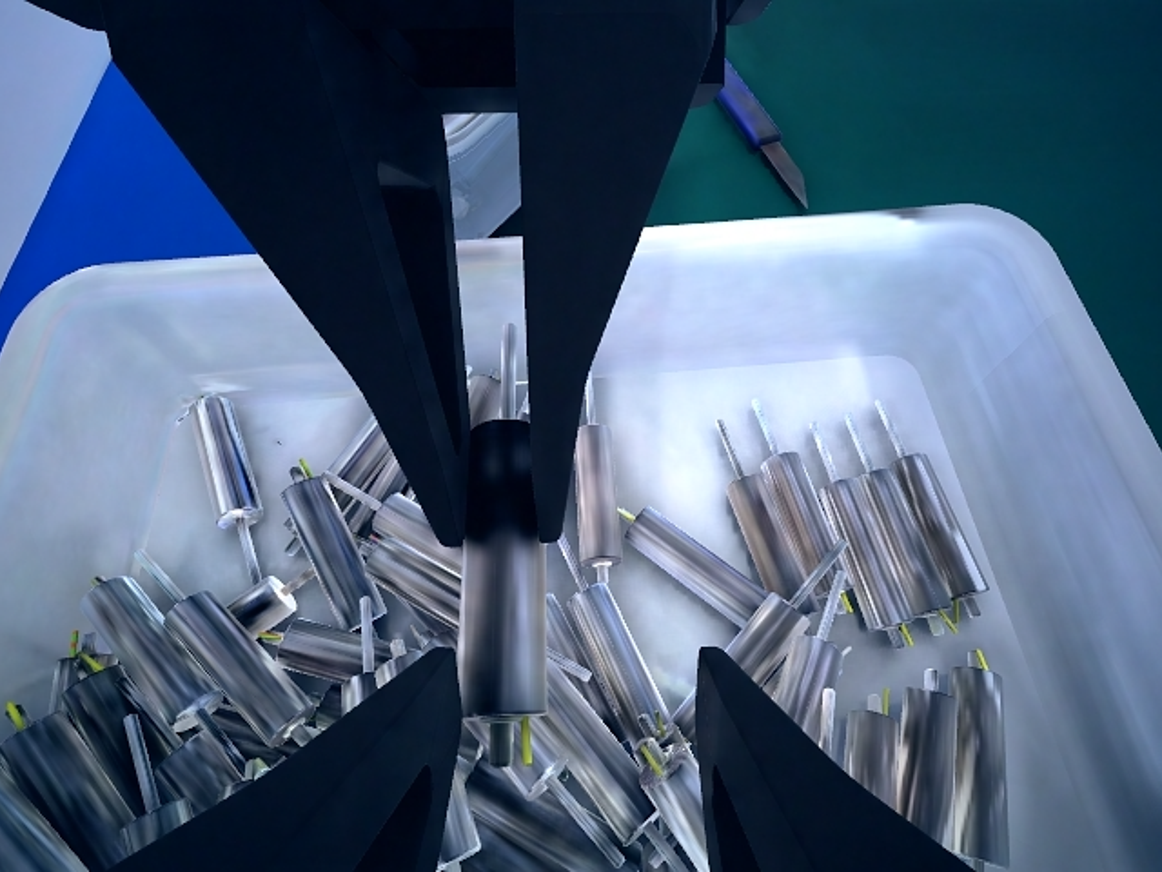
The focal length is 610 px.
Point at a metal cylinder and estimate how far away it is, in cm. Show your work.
Pixel: (507, 669)
Opposite edges: (499, 408), (503, 766)
Span in the image = sqrt((503 - 499)^2 + (766 - 408)^2) = 358 px
Real span: about 5.9 cm
Depth = focal length * real span / span in the image = 610 * 5.9 / 358 = 10.1 cm
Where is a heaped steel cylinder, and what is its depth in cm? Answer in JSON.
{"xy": [966, 580], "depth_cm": 20.0}
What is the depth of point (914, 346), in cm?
25.4
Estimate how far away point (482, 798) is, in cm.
16.0
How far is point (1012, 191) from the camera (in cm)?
30.7
